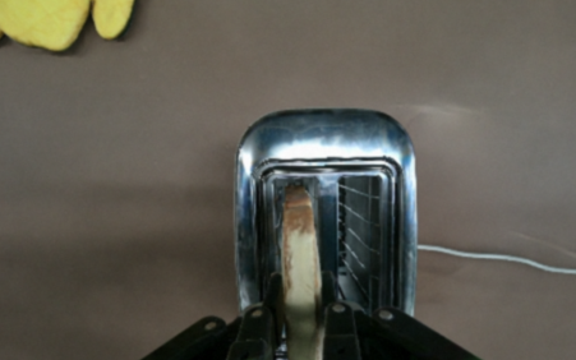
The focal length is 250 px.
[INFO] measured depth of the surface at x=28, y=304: 15 inches.
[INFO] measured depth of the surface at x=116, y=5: 14 inches.
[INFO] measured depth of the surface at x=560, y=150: 15 inches.
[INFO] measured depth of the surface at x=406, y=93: 15 inches.
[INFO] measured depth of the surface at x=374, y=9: 15 inches.
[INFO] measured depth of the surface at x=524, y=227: 15 inches.
